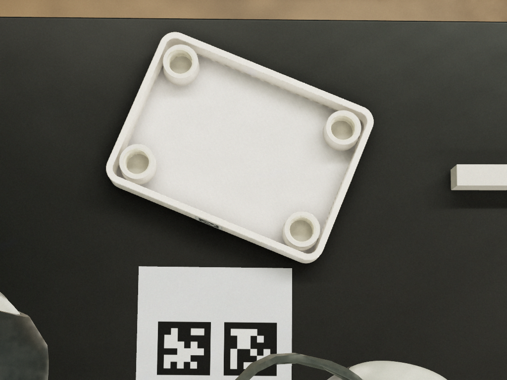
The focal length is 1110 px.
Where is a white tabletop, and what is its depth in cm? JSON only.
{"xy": [262, 176], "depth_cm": 103.0}
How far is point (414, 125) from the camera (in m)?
1.048
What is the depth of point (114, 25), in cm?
105.5
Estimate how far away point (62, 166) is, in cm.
103.3
